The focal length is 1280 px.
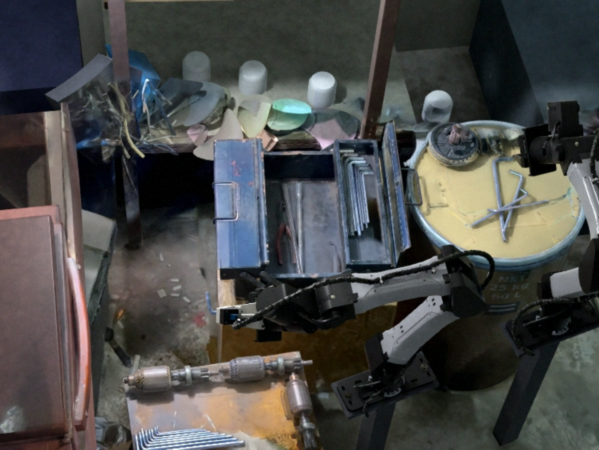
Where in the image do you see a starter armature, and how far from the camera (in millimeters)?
(236,373), 2779 millimeters

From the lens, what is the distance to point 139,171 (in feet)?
11.238

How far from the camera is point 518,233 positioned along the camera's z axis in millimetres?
2869

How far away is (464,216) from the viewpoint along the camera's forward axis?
2888 mm

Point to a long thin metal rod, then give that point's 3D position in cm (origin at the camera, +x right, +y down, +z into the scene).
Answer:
(295, 248), at (-1.0, 5.5, 299.4)

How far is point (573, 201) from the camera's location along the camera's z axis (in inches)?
115.42

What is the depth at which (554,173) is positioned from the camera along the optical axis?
2974 millimetres

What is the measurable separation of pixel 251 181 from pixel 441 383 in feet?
2.534

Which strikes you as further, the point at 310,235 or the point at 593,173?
the point at 310,235

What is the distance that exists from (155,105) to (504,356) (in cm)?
106.6

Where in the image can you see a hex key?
[349,154]

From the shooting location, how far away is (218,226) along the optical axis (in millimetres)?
2858

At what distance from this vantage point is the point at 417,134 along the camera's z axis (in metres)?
3.249

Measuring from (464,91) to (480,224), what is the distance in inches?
43.06

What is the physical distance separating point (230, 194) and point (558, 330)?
0.784 m

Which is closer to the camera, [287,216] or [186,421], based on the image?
[186,421]

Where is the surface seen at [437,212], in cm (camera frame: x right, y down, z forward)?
(31.1, -2.9, 289.1)

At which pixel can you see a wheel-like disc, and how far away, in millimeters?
(455, 146), 2960 millimeters

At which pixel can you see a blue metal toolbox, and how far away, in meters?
(245, 181), 2.930 meters

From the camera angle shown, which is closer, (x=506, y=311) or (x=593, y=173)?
(x=593, y=173)

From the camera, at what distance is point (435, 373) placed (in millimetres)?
3252

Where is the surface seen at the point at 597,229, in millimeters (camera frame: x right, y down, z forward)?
(553, 8, 2391)
